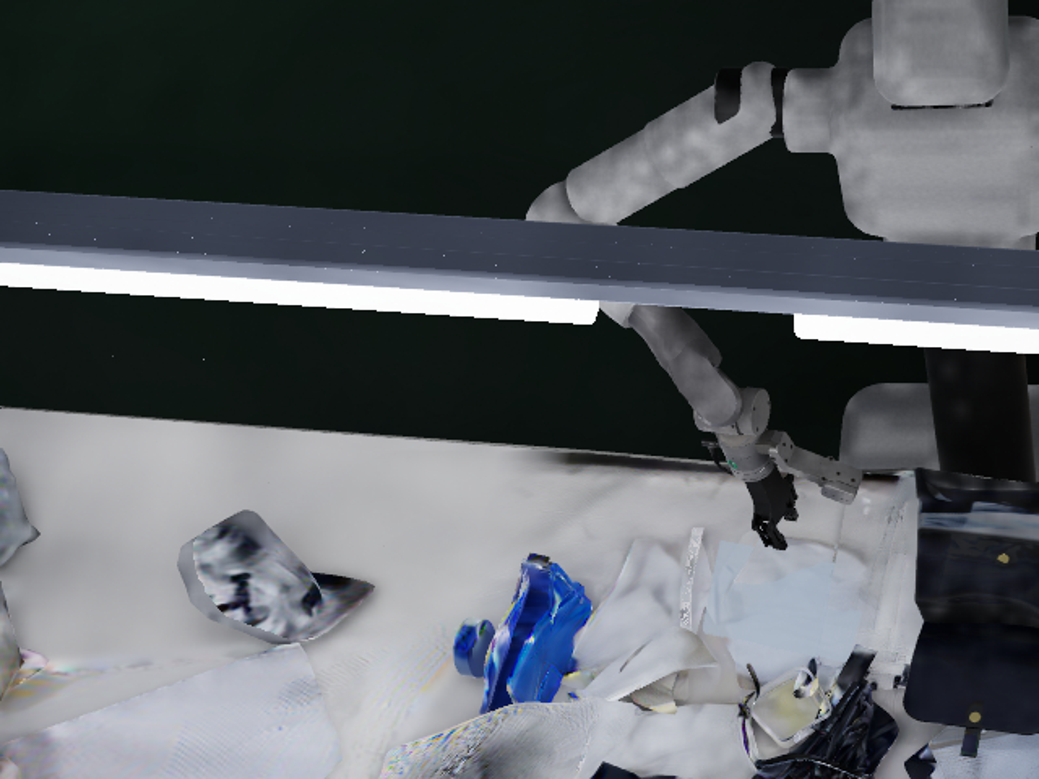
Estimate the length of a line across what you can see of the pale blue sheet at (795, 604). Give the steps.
True span ~ 20.0 cm
Opposite edges: (711, 587), (860, 618)
Span in the image = sqrt((860 - 711)**2 + (618 - 587)**2) = 152 px
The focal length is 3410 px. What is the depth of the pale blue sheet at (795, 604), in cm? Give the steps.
Distance from the camera = focal length * true span / span in the image = 3410 * 20.0 / 152 = 448.7 cm
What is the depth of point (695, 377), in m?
4.117
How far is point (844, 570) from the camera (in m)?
4.374
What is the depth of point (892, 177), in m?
4.039
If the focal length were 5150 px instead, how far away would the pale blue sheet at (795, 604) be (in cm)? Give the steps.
Distance from the camera = focal length * true span / span in the image = 5150 * 20.0 / 152 = 677.6 cm
